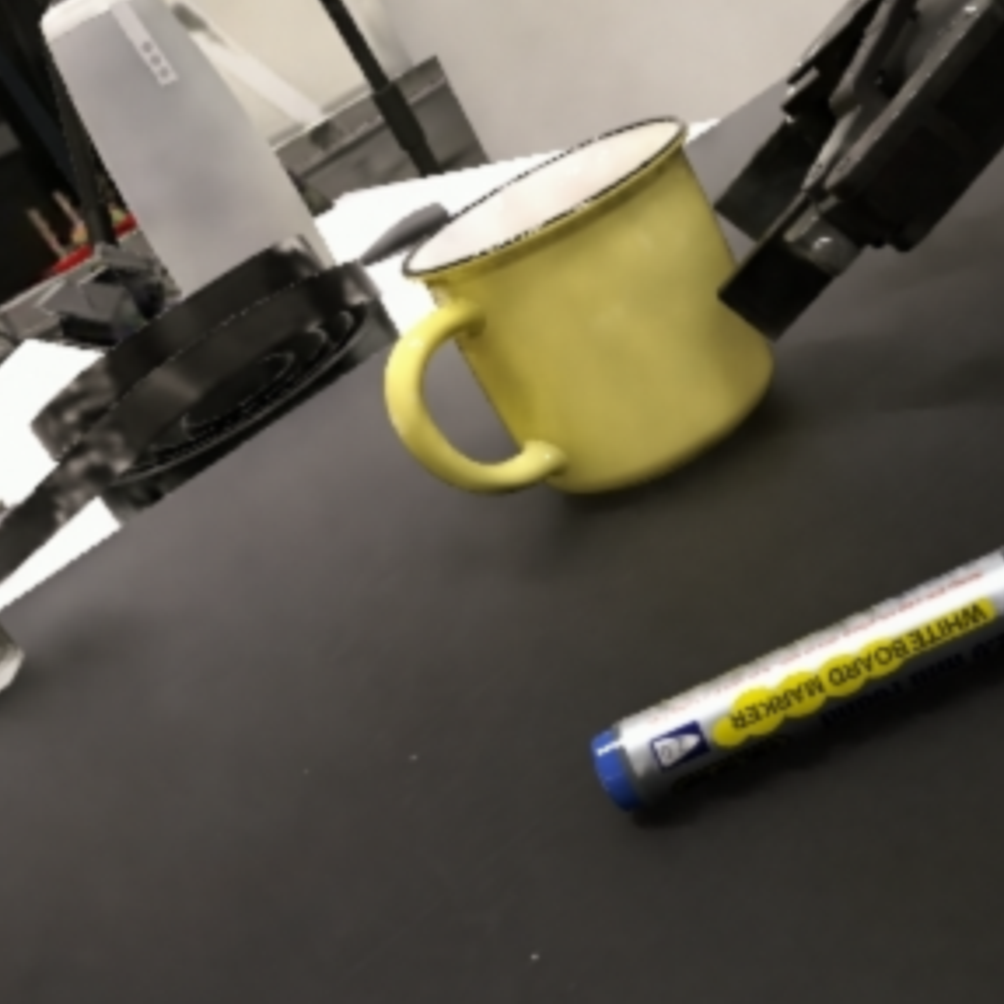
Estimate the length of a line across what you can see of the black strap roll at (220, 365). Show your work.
True span ≈ 22.6 cm
Edge pixels: (17, 504), (363, 269)
Span in the image = sqrt((363 - 17)^2 + (504 - 269)^2) = 418 px
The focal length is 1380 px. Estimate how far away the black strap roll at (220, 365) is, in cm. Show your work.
Distance = focal length * true span / span in the image = 1380 * 22.6 / 418 = 74.6 cm
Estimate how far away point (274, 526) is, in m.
0.559
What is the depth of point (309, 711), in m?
0.393
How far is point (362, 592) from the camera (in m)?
0.452
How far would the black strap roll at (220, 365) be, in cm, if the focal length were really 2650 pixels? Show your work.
Distance = focal length * true span / span in the image = 2650 * 22.6 / 418 = 143.3 cm
